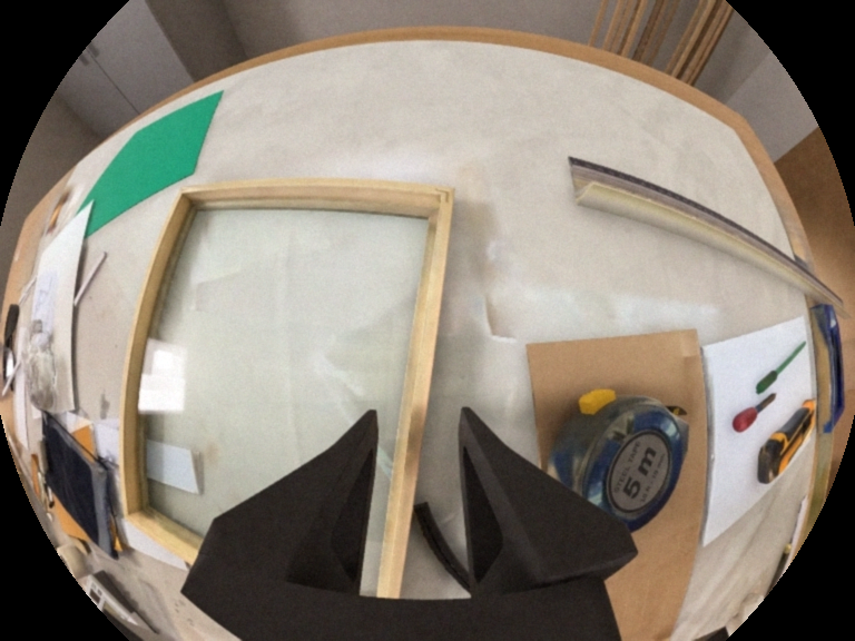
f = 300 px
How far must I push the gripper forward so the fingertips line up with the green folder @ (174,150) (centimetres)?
14.0
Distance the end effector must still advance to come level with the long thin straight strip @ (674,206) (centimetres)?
10.2
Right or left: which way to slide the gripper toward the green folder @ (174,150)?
left
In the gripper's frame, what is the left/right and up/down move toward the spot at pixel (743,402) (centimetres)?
right: 25.0; down: 3.4
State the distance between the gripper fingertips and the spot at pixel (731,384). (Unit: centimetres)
23.3
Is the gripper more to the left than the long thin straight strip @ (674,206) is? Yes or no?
Yes
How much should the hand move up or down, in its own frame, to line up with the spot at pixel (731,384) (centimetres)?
down: 2.0
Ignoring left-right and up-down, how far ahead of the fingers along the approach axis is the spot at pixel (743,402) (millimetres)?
11
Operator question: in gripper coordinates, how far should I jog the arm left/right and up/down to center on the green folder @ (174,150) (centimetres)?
left: 22.7; up: 15.0
